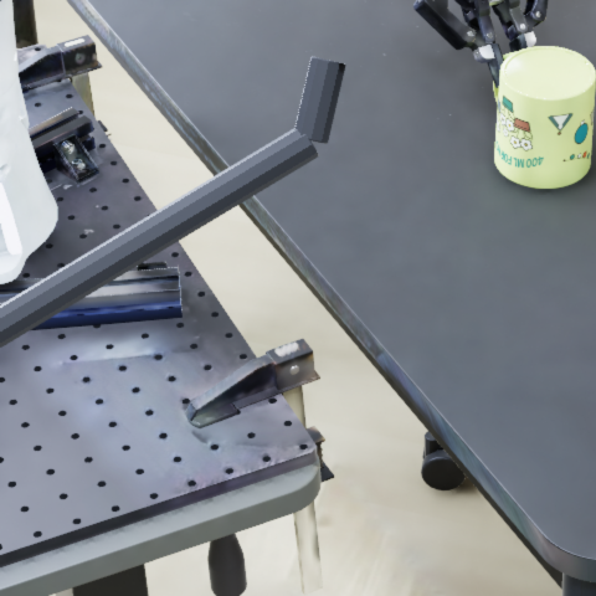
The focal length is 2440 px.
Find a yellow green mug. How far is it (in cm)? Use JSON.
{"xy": [553, 99], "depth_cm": 208.9}
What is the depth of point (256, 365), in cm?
186.4
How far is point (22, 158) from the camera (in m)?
1.94
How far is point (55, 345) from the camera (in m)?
1.94
